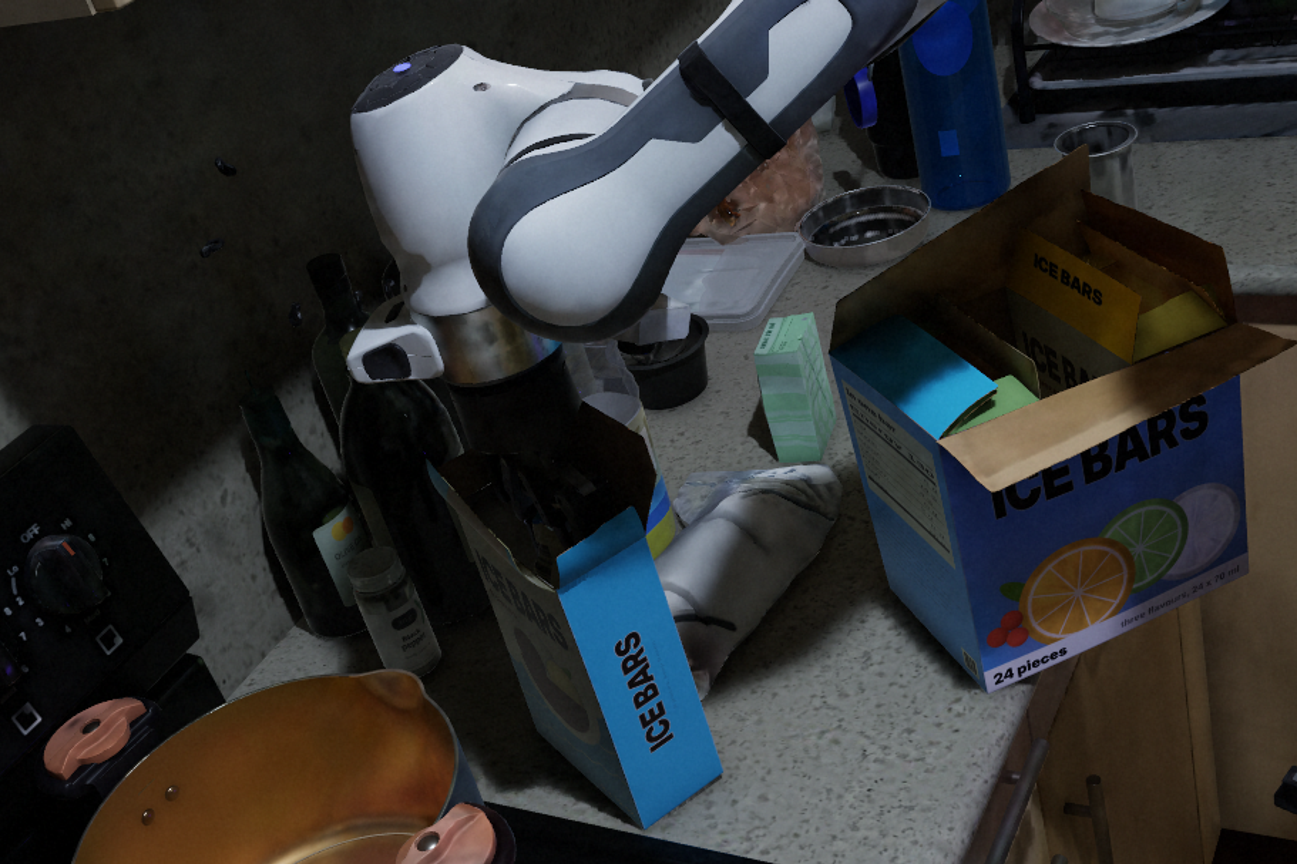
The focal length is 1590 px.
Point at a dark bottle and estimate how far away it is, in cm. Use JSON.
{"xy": [301, 531], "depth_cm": 126.2}
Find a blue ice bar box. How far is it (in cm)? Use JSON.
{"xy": [1064, 481], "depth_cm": 99.0}
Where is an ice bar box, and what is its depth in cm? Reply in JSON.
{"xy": [647, 718], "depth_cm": 100.8}
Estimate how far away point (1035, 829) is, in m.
1.225
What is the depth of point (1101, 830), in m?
1.280
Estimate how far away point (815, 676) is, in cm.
112.3
